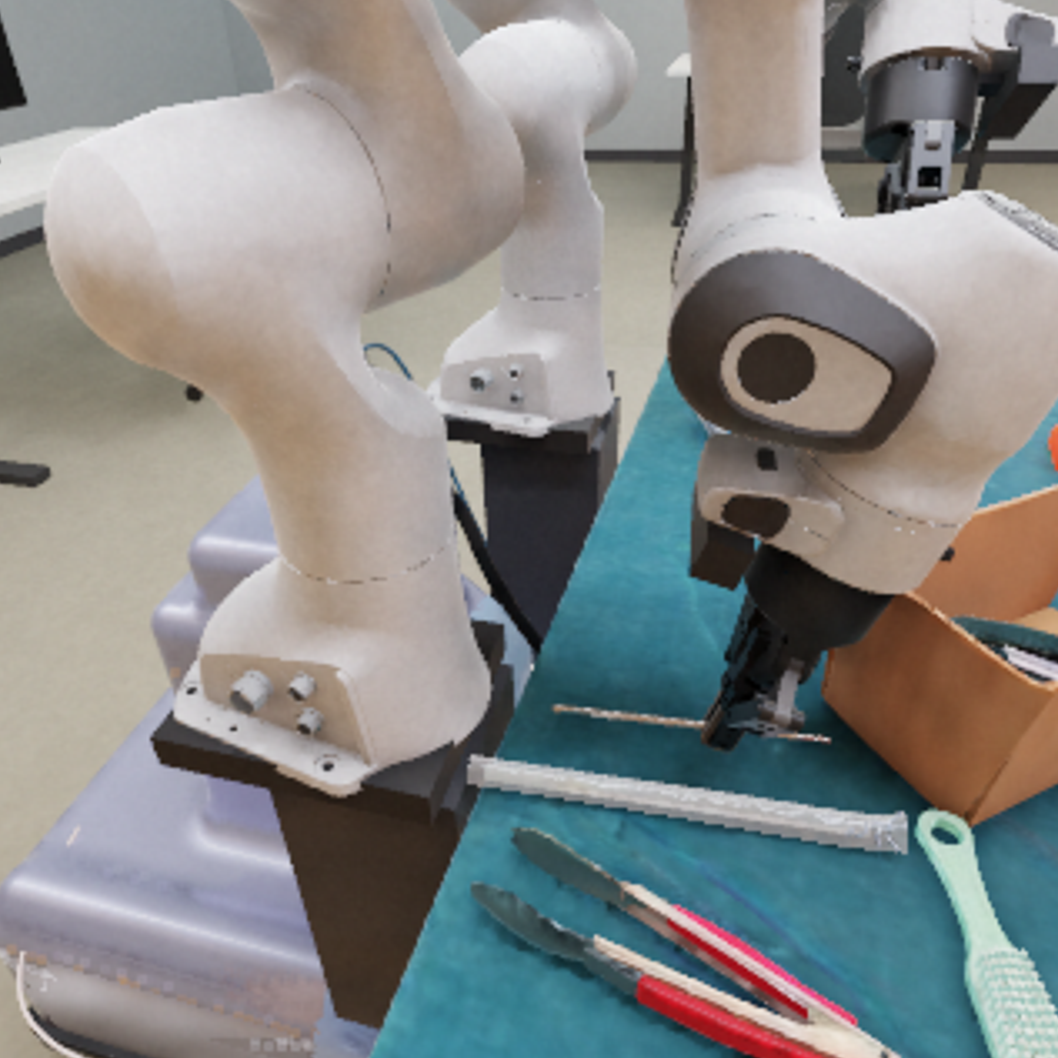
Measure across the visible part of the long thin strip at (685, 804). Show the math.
Real span ≈ 27.0 cm
Opposite edges: (467, 776), (907, 834)
Span in pixels = sqrt((907 - 467)^2 + (834 - 776)^2) = 444 px
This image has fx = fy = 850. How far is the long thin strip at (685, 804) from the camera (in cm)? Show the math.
Depth = focal length * real span / span in pixels = 850 * 27.0 / 444 = 51.7 cm
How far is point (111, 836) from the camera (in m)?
0.965
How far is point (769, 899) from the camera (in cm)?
48.3
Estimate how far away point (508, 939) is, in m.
0.470
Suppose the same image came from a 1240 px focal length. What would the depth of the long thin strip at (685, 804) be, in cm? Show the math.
Depth = focal length * real span / span in pixels = 1240 * 27.0 / 444 = 75.4 cm
